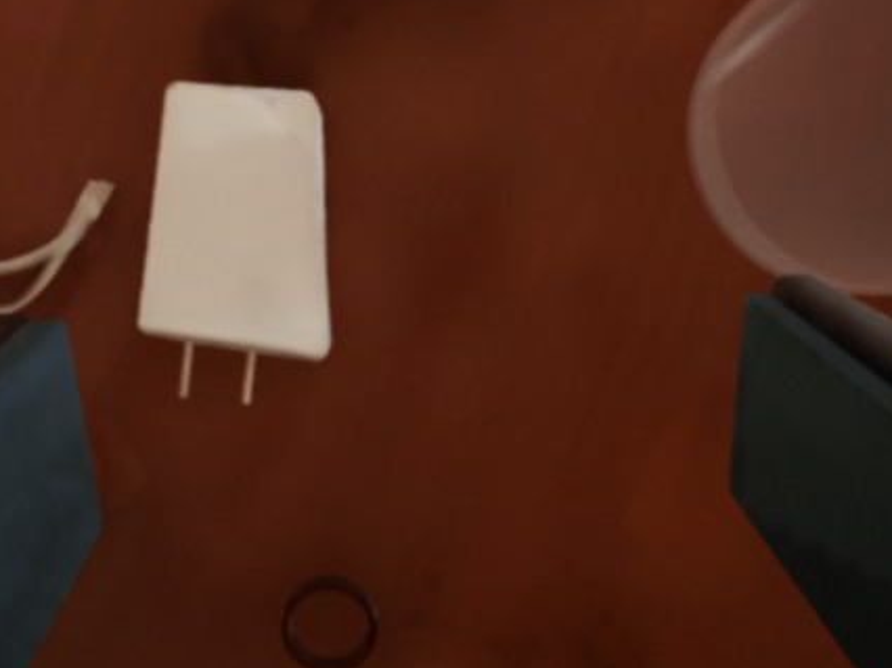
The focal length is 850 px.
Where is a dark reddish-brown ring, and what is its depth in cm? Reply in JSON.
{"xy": [317, 585], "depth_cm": 18.7}
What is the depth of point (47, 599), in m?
0.068
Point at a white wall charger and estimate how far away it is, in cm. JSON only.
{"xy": [258, 153], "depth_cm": 17.1}
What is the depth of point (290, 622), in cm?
19.0
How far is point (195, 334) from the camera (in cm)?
17.2
